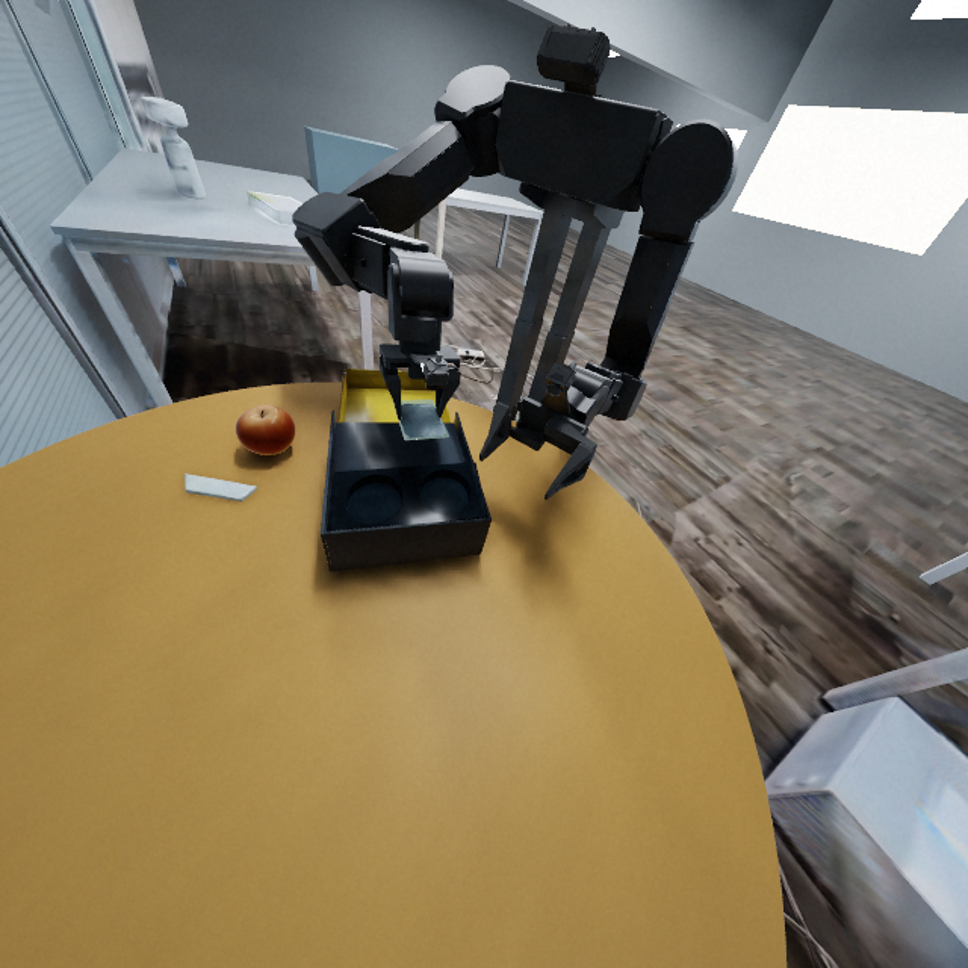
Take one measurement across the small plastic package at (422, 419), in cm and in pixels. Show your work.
Real span ≈ 6.5 cm
Opposite edges: (399, 421), (441, 418)
Apparent span = √((441 - 399)² + (421 - 418)²) = 42 px
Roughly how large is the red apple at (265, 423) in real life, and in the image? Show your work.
Real span ≈ 7.8 cm
Opposite edges: (265, 405), (265, 455)
Apparent span = 455 - 405 = 50 px
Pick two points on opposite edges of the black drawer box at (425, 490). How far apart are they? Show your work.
Real span ≈ 20.8 cm
Opposite edges: (323, 490), (482, 490)
Apparent span = 482 - 323 = 159 px
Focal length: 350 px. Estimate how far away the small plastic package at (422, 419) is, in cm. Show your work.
Depth = focal length · real span / apparent span = 350 · 6.5 / 42 = 54.2 cm
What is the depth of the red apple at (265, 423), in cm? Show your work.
Depth = focal length · real span / apparent span = 350 · 7.8 / 50 = 54.6 cm
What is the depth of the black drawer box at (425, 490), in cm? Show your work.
Depth = focal length · real span / apparent span = 350 · 20.8 / 159 = 45.8 cm
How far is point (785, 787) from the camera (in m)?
0.928
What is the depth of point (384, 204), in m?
0.616
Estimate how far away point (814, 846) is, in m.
0.863
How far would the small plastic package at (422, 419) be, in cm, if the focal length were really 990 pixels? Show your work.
Depth = focal length · real span / apparent span = 990 · 6.5 / 42 = 153.2 cm
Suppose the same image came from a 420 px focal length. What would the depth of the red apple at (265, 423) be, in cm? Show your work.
Depth = focal length · real span / apparent span = 420 · 7.8 / 50 = 65.5 cm
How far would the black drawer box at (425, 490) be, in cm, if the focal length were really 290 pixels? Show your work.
Depth = focal length · real span / apparent span = 290 · 20.8 / 159 = 37.9 cm
